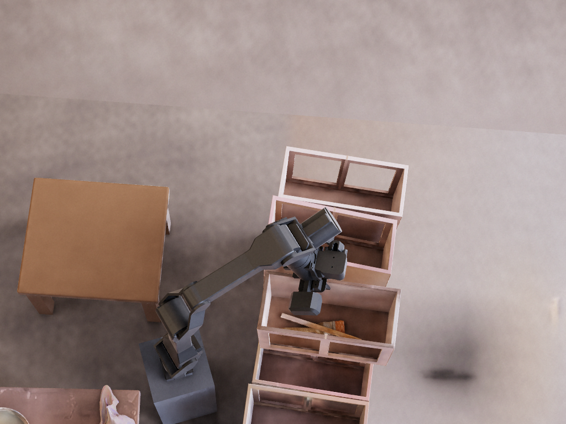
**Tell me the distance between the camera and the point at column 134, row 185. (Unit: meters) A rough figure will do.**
2.6 meters

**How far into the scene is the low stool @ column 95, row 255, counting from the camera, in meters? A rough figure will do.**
2.6 meters

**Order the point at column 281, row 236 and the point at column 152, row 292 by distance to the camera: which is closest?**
The point at column 281, row 236

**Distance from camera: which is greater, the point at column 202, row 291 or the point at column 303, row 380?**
The point at column 303, row 380

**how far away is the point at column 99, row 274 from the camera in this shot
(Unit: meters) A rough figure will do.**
2.6 meters

